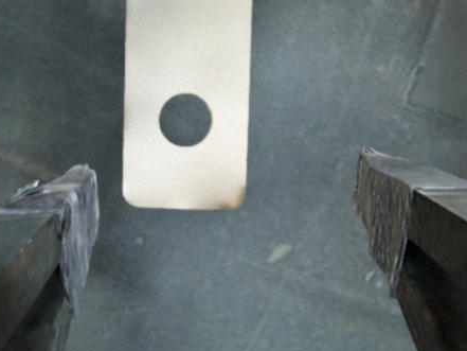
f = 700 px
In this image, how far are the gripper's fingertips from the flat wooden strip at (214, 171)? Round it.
About 1 inch straight-line.

